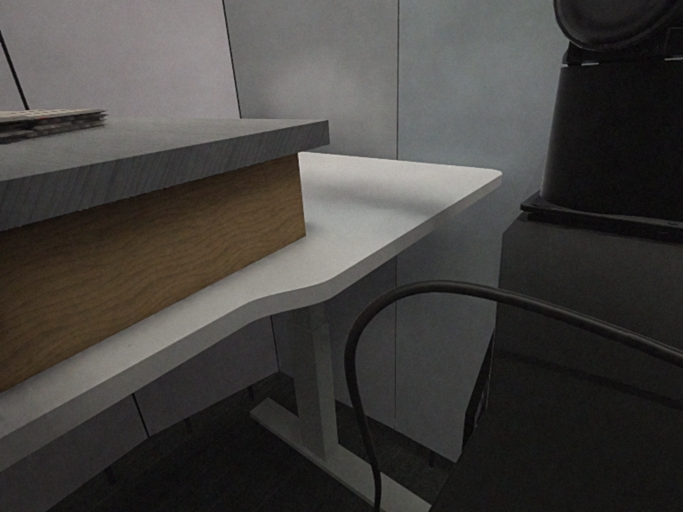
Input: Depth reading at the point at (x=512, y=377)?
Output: 128 mm
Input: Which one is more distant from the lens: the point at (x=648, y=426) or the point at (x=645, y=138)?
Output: The point at (x=645, y=138)
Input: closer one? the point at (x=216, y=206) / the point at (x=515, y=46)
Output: The point at (x=216, y=206)
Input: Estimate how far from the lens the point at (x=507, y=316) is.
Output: 160 mm
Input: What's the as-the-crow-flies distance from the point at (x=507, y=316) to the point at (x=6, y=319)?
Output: 231 mm
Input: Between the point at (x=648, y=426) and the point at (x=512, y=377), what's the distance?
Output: 36 mm
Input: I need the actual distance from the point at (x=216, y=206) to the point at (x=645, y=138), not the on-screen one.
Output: 262 mm
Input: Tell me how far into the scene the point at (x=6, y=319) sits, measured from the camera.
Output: 186 mm
